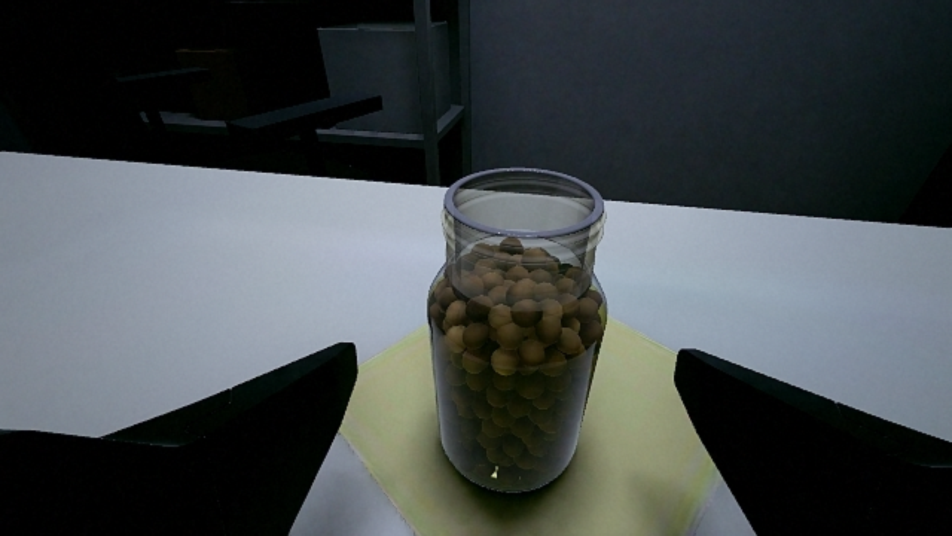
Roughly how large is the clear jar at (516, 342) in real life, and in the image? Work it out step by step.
Real size ≈ 9.1 cm
Edge pixels: (516, 168), (516, 492)
Apparent size = 492 - 168 = 324 px
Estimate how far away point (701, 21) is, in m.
1.129
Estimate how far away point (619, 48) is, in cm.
120.6
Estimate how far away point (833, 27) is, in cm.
107.6
